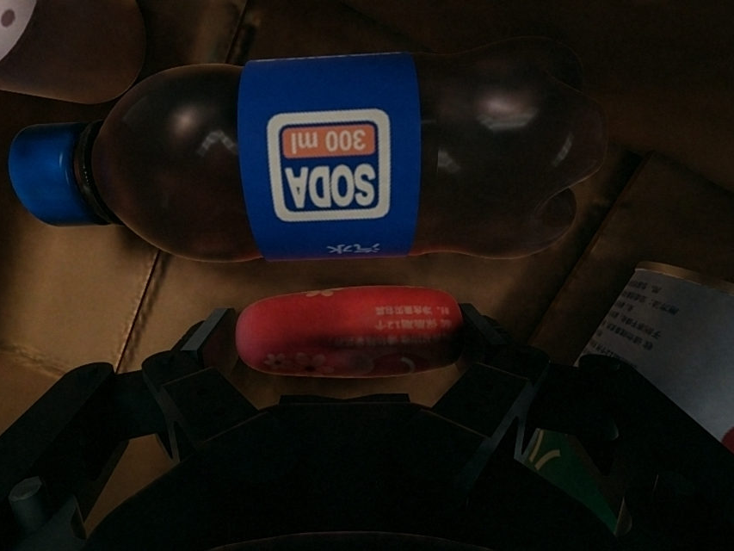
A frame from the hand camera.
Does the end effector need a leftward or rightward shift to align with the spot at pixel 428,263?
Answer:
right
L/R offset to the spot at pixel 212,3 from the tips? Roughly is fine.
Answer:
left by 5 centimetres
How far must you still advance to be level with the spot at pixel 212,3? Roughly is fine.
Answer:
around 1 centimetre
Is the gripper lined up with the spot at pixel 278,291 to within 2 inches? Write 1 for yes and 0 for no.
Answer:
1
